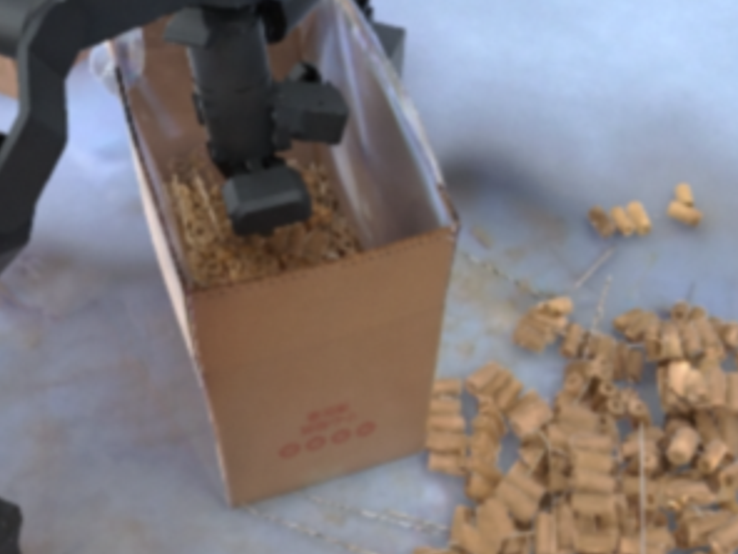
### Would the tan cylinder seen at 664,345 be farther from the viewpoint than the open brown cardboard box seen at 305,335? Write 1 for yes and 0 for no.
1

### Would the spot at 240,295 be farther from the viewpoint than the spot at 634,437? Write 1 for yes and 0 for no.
0

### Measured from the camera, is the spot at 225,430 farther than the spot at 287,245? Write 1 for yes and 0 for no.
0

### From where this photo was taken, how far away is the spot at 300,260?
About 33.4 in

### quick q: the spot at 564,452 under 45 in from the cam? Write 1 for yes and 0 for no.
1

